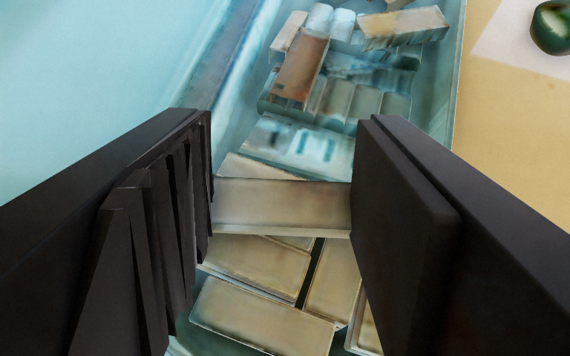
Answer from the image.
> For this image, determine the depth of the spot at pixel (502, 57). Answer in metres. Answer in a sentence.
From where the picture was taken, the spot at pixel (502, 57) is about 0.154 m away.
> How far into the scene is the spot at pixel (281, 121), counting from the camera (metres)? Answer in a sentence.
Along the camera's viewing axis, the spot at pixel (281, 121) is 0.131 m out.
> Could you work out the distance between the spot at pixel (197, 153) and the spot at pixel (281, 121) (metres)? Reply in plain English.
Straight-line distance, the spot at pixel (197, 153) to the spot at pixel (281, 121): 0.067 m.
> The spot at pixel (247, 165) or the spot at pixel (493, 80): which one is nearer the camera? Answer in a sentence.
Of the spot at pixel (247, 165) and the spot at pixel (493, 80), nearest the camera position is the spot at pixel (247, 165).
